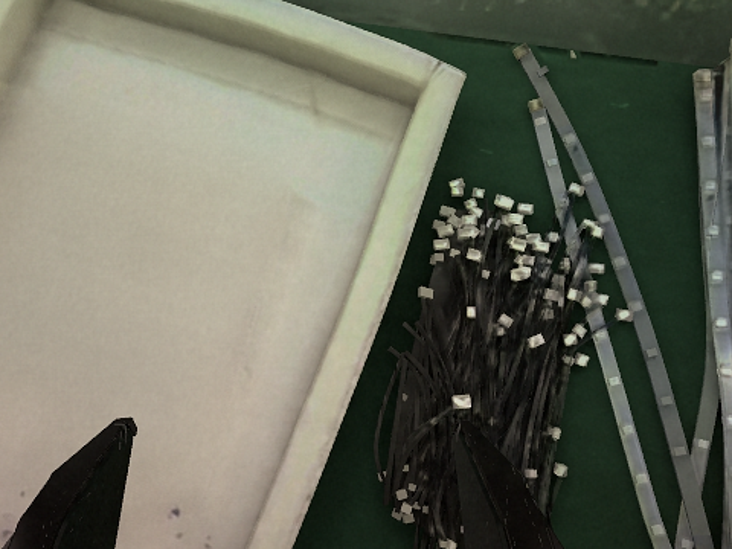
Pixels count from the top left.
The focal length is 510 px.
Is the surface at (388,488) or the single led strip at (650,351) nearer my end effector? the surface at (388,488)
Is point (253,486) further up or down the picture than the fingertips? down
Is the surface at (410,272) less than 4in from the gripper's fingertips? no
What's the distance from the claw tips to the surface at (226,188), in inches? 8.4in
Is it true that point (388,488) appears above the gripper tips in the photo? no
